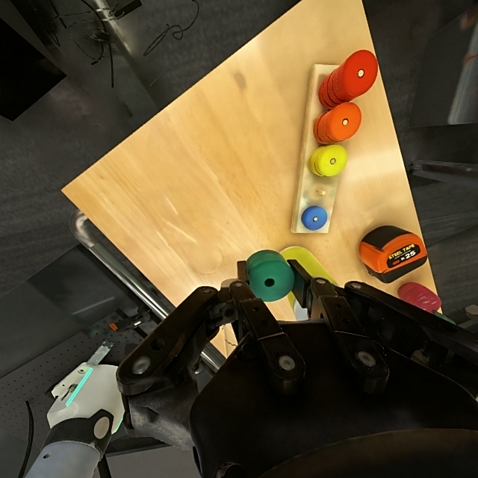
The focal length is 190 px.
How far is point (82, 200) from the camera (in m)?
0.28
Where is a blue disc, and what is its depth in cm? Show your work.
Position in the image: (311, 222)
Edge pixels: (305, 226), (323, 208)
Apparent span = √((323 - 305)² + (226 - 208)²) = 25 px
True span ≈ 3.7 cm
Depth = focal length × true span / apparent span = 190 × 3.7 / 25 = 28.1 cm
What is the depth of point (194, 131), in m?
0.26
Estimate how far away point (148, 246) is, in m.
0.32
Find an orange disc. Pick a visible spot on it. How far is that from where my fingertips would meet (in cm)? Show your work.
Where the fingertips would meet: at (265, 271), depth ≈ 16.1 cm
Orange disc: at (336, 129), depth ≈ 21.7 cm
Ahead = object depth - fingertip depth = 21.7 - 16.1 = 5.6 cm
Right of the fingertips ≈ 8.9 cm
Down from the fingertips ≈ -15.3 cm
Total distance = √(ahead² + right² + down²) = √(5.6² + 8.9² + (-15.3)²) = 18.6 cm
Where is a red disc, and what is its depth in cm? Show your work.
Position in the image: (357, 60)
Edge pixels: (343, 61), (370, 87)
Apparent span = √((370 - 343)² + (87 - 61)²) = 37 px
True span ≈ 3.8 cm
Depth = focal length × true span / apparent span = 190 × 3.8 / 37 = 19.5 cm
